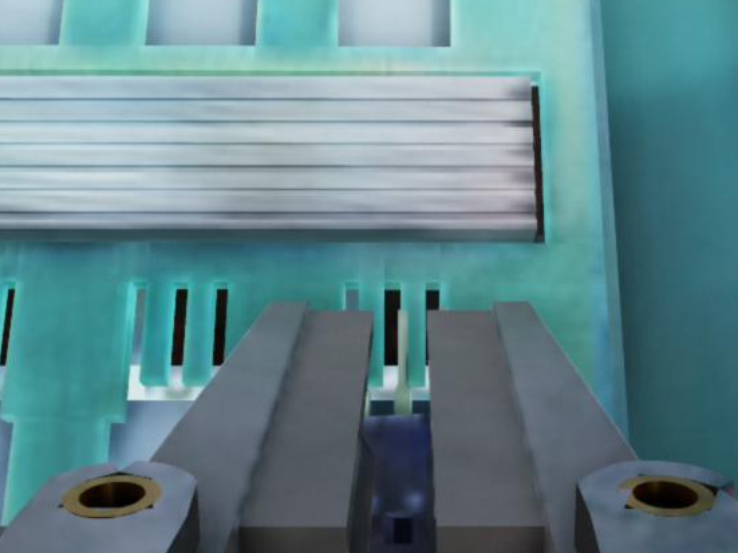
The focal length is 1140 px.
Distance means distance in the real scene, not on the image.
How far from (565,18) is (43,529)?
12.0 centimetres

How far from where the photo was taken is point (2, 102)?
160 mm

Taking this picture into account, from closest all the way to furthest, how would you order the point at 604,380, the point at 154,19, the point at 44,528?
the point at 44,528 < the point at 604,380 < the point at 154,19

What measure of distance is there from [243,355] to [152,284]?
0.139 ft

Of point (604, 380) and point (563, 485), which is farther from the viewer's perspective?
point (604, 380)

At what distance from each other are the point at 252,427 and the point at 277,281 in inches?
2.29

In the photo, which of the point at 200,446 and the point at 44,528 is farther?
the point at 200,446

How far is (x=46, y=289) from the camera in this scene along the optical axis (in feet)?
0.501

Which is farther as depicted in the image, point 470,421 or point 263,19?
point 263,19

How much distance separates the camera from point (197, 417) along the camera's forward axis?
9.8cm

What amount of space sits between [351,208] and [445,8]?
0.038m

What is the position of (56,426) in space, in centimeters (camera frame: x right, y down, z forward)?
(-4.0, 1.9, 14.7)

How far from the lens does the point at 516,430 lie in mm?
96

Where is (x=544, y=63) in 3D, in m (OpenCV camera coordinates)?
(0.025, -0.030, 0.162)

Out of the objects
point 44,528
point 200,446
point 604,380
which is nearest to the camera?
point 44,528

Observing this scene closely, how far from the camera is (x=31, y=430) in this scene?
0.481 feet

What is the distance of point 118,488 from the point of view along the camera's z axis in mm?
73

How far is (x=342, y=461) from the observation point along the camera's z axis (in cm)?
9.0

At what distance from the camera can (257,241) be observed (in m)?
0.157

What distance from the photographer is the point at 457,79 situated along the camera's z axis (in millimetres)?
158

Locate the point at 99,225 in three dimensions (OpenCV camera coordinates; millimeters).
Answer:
(-36, -7, 153)
